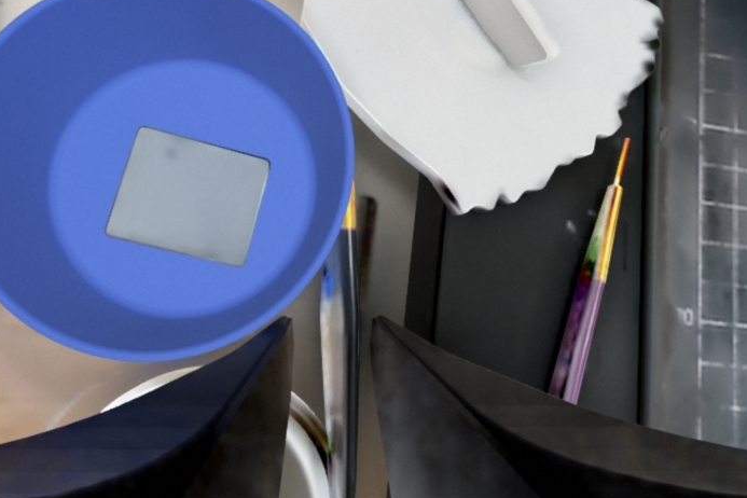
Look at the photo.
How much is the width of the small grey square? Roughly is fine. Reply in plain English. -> The span of the small grey square from edge to edge is 4 cm.
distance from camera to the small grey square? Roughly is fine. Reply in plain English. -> The small grey square has a depth from the camera of 12 cm.
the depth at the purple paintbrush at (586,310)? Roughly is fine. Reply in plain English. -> The purple paintbrush at (586,310) is at a depth of 10 cm.
